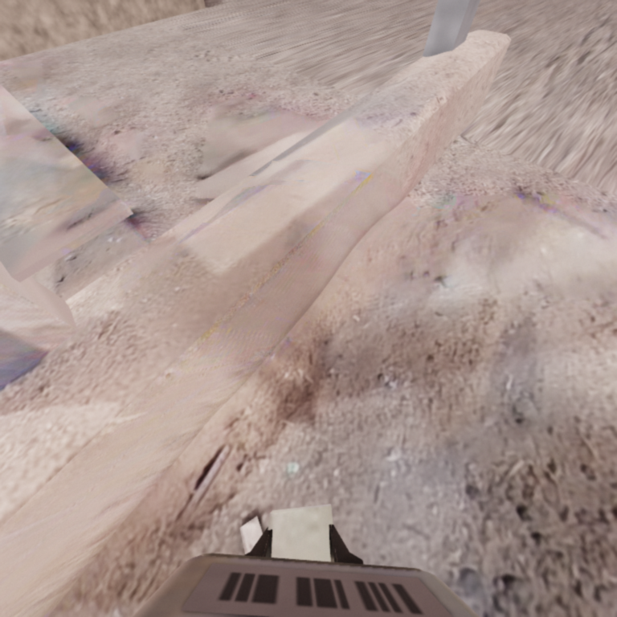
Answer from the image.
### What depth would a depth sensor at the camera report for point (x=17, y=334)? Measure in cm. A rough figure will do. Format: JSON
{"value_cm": 14}

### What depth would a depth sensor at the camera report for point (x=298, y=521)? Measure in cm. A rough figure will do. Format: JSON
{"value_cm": 14}

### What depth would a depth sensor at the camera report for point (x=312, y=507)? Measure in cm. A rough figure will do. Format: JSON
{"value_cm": 15}

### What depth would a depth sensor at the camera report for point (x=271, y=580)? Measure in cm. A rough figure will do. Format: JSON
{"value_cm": 3}

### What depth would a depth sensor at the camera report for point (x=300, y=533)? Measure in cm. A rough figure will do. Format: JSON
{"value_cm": 14}

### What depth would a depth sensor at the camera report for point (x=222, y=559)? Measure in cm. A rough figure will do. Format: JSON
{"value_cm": 4}

